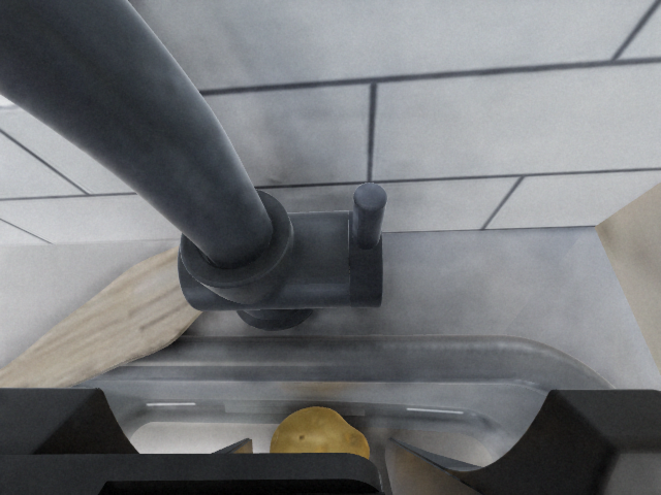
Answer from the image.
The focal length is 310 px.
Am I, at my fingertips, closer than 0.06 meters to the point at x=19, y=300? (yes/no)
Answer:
no
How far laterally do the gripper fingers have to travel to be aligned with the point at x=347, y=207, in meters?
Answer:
right: 0.011
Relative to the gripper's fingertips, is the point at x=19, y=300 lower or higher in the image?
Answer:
higher
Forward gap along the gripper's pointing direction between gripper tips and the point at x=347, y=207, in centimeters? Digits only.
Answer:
0.7
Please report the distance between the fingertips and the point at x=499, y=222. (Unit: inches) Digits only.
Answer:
4.9
